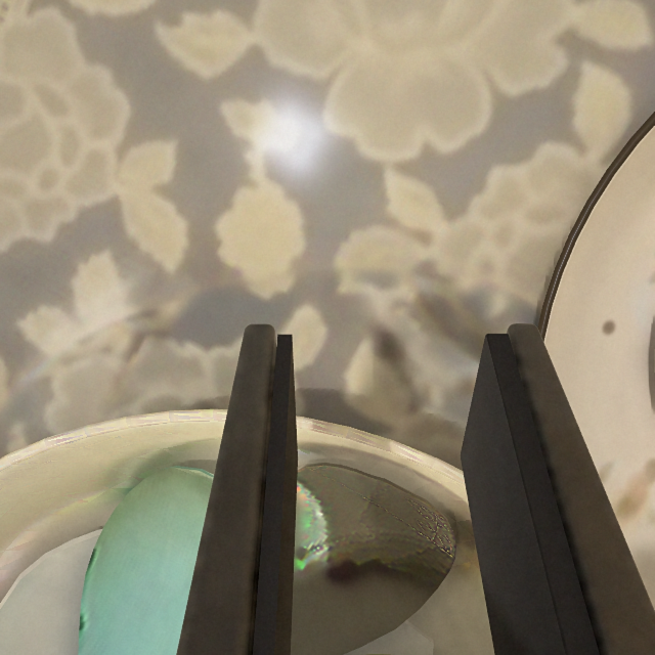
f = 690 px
From the viewpoint, the surface at (x=111, y=499) is farther than the surface at (x=151, y=436) by approximately 33 mm.
The camera's distance to the surface at (x=476, y=499) comes out to 102 mm.
The camera is separated from the surface at (x=256, y=615) by 66 mm.
The distance from the camera to the surface at (x=624, y=571) is 68 mm.
Straight-line distance, the surface at (x=151, y=436) to the surface at (x=252, y=416): 103 mm.
